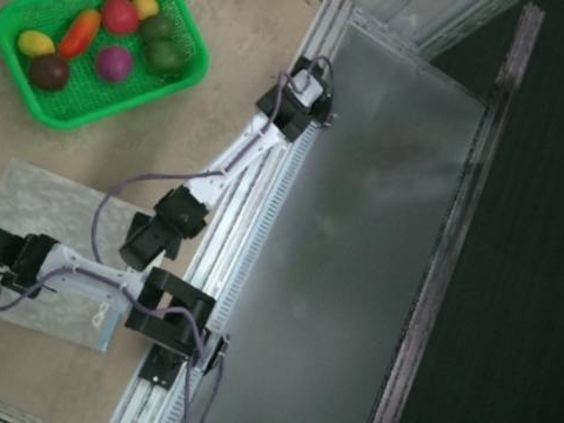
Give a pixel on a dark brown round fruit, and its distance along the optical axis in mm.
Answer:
(49,66), 1196 mm

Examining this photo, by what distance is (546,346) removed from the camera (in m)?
2.58

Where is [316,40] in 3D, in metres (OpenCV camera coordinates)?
(0.084, -0.414, 1.511)

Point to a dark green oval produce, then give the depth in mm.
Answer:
(163, 58), 1293 mm

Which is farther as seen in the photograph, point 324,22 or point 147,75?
point 324,22

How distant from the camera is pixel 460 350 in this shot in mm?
2425

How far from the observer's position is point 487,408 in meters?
2.42

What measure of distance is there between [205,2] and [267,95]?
51.7cm

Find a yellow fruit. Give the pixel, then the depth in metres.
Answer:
[26, 41], 1.214 metres

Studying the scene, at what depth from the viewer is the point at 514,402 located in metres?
2.47

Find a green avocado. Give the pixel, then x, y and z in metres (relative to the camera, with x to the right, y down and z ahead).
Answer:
(155,21), at (-0.263, -0.396, 1.297)

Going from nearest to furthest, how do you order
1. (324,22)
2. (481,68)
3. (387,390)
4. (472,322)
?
(387,390), (324,22), (472,322), (481,68)

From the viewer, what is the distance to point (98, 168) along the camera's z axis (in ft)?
4.17

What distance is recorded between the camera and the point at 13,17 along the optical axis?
118.9cm

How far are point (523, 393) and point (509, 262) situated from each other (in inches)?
20.54

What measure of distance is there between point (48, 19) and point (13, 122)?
222mm

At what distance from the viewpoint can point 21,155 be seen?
4.015 feet

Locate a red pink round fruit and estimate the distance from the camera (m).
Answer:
(126, 21), 1.280 m

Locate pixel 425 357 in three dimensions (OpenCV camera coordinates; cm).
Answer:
(54.5, 55.5, 236.6)

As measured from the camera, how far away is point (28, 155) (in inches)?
48.36

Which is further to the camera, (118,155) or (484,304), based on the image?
(484,304)

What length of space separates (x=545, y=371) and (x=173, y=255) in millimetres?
1958
